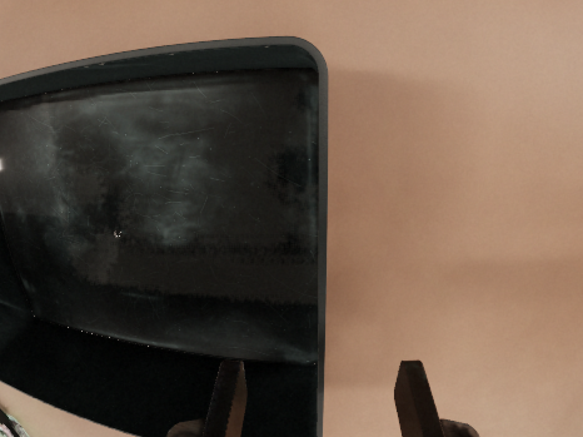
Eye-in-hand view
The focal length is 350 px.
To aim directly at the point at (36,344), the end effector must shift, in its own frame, down.
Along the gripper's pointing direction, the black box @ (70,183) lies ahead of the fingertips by 13 cm.
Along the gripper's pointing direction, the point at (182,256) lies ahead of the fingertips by 12 cm.
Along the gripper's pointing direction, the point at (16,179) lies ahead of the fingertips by 13 cm.
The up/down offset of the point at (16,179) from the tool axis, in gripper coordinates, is 4 cm up.
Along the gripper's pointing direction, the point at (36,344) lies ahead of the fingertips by 10 cm.
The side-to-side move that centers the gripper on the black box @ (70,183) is 19 cm to the left.
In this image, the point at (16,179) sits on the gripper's left.
